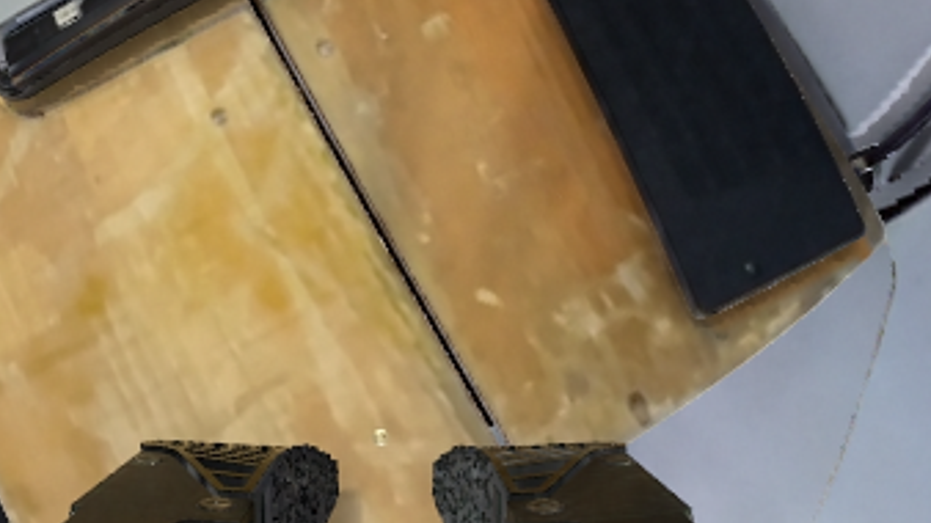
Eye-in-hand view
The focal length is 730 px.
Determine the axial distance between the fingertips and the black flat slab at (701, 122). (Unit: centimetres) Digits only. 2.6
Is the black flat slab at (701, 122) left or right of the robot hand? right
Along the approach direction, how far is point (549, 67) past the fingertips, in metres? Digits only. 0.038
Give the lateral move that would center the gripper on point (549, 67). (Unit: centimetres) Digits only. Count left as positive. -4.7
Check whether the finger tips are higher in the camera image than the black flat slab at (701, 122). no
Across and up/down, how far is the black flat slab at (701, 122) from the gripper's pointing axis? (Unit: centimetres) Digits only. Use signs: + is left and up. [-8.9, 8.5]
